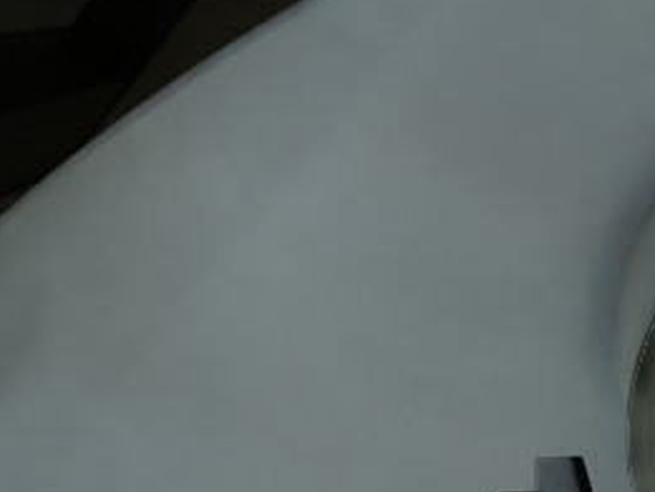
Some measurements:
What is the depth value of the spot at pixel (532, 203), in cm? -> 24.9 cm.
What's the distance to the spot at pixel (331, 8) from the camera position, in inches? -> 9.7 in.
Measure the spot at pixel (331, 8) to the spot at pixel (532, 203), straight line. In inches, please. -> 2.3 in.
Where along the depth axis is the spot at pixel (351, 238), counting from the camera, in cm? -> 25.6 cm.
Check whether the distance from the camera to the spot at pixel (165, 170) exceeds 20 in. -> No.
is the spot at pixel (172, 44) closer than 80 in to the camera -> Yes.
